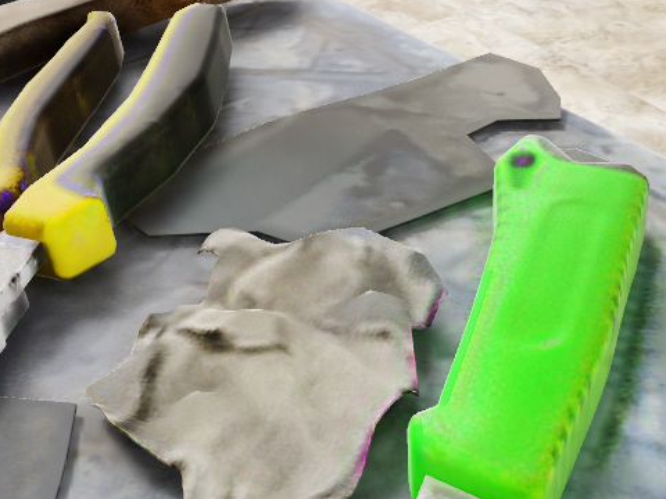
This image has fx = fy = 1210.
**Compute the depth of the crumpled grey-beige scrap located at (235, 363) in camera coordinates. Measure in cm. Just the number.**
23.2

**Find the depth of pixel (260, 135). Measure in cm. Just the number.**
32.8

**i need the depth for pixel (333, 96)
Measure in cm. Just the number.**
35.2

**Work out how far pixel (433, 480) is from the camera's viewpoint. Measure in cm. Just the number.**
19.6

**Seen from the camera, which is farther off, pixel (18, 201) or pixel (63, 78)?**
pixel (63, 78)

**Estimate depth: pixel (310, 111). Measure in cm. Just the number.**
33.9

**Distance of pixel (18, 103) from the lens (cm)? Just the number.**
32.1

**Find the distance between the crumpled grey-beige scrap located at (235, 363) and pixel (333, 96). Measure in cm. Just the number.**
13.9

